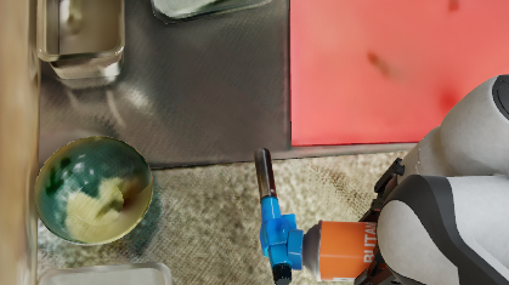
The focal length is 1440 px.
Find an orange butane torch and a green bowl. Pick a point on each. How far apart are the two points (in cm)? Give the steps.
Orange butane torch: at (346, 249), depth ≈ 150.9 cm
Green bowl: at (85, 184), depth ≈ 174.5 cm
Gap across the image ≈ 31.7 cm
Depth gap = 174.5 - 150.9 = 23.6 cm
Straight-line distance = √(gap across the image² + depth gap²) = √(31.7² + 23.6²) = 39.5 cm
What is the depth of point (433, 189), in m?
1.223
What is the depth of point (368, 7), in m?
1.829
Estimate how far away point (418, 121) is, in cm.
176.0
